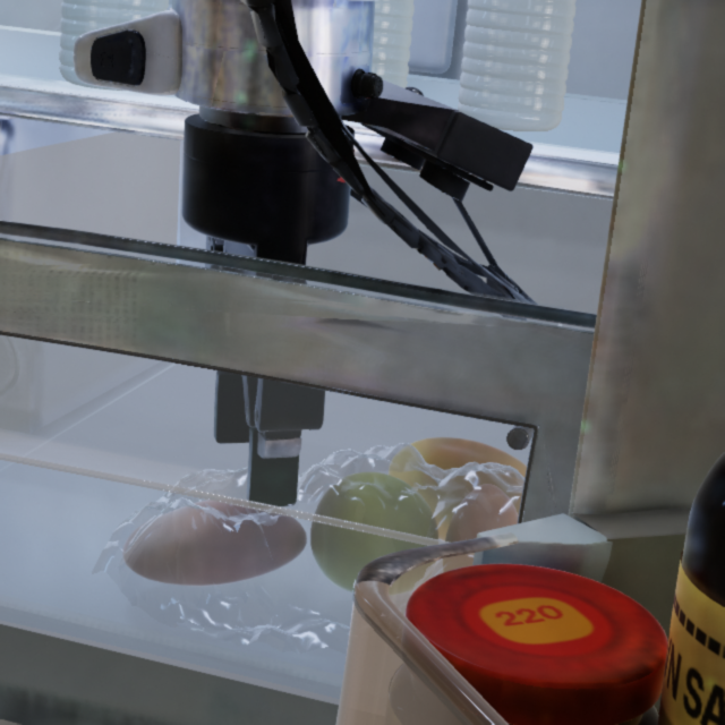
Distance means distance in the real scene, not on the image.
| direct distance pixel <657, 704>–pixel <608, 248> | 0.14 metres |
| direct distance pixel <503, 564>–pixel <394, 357> | 0.13 metres |
| direct distance pixel <682, 326>–pixel <256, 135> | 0.24 metres |
| pixel <682, 326> depth from viewpoint | 0.42 metres |
| range to pixel <608, 248> | 0.40 metres |
| pixel <256, 135> depth estimate | 0.59 metres |
